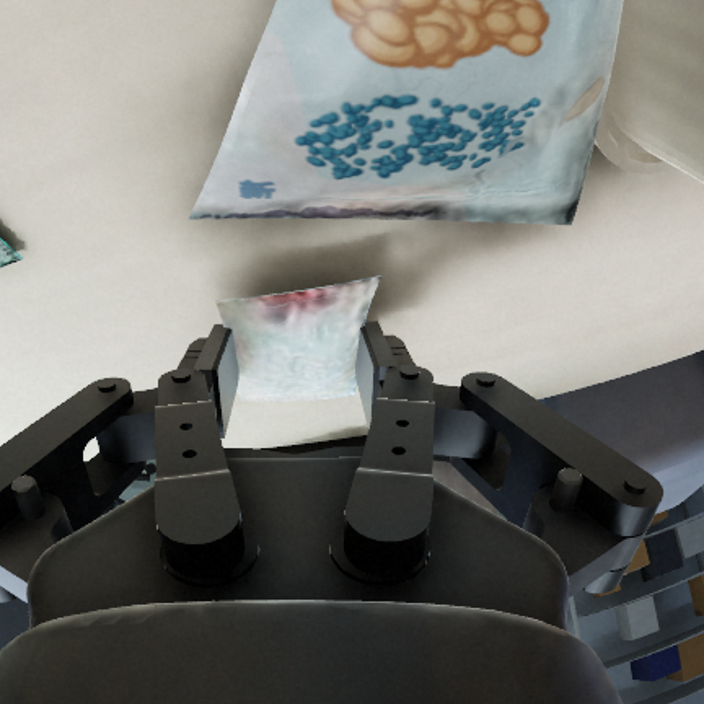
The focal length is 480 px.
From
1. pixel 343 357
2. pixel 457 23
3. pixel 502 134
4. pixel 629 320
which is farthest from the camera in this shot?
pixel 629 320

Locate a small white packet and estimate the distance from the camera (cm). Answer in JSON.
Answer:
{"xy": [320, 339], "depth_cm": 14.9}

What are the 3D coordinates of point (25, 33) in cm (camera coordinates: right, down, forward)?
(-7.9, -7.4, 7.6)

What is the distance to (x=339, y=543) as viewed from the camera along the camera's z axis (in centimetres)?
6.8

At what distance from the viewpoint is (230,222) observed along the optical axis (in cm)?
13.3

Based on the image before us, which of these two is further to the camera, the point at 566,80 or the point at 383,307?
the point at 383,307

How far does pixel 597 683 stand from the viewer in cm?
3.1

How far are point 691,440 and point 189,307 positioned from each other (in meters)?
0.422

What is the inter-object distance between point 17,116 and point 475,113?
0.383 feet

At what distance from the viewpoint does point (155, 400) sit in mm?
113

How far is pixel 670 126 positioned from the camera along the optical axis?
8.5 cm

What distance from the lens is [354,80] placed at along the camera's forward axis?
78mm

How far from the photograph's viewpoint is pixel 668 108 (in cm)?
8.2

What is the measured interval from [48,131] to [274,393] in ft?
0.389

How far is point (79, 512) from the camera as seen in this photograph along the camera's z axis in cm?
9.0

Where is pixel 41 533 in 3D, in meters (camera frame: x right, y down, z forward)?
(-0.054, 0.035, 0.070)

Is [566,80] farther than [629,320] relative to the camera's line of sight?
No

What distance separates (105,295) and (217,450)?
10.5cm
